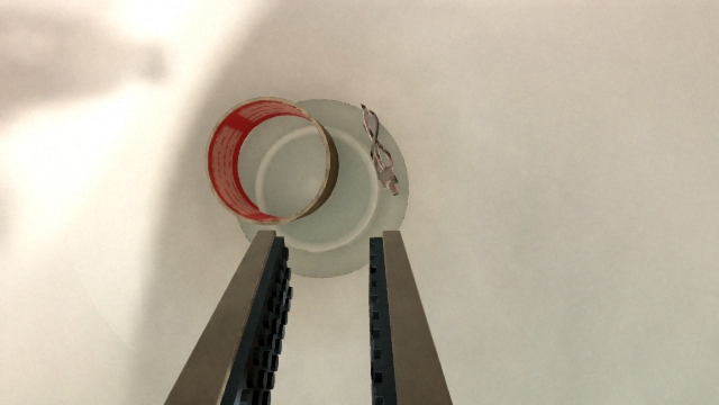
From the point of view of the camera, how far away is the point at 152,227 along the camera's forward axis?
23.4 centimetres

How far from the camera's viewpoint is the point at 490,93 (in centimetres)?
17.1

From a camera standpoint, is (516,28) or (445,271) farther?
(445,271)

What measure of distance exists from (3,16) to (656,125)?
0.225 m

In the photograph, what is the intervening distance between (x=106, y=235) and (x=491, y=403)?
0.649ft

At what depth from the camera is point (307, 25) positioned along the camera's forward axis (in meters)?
0.221

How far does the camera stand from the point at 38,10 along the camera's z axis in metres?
0.159

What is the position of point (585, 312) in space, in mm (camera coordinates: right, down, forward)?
(69, 33, 120)

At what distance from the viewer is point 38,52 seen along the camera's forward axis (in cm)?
16.7

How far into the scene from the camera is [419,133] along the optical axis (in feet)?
0.824

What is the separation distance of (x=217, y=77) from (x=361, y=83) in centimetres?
9.0

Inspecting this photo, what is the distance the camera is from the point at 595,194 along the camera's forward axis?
124 millimetres

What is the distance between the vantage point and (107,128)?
0.206 metres

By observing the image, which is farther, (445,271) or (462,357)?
(445,271)

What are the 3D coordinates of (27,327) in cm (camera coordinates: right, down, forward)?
(-13.5, 5.1, 16.2)

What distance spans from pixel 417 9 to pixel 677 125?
118mm

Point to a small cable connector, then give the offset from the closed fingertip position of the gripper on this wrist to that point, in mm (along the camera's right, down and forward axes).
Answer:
(385,179), offset (26, -33, 190)

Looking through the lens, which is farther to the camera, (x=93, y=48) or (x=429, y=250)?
(x=429, y=250)
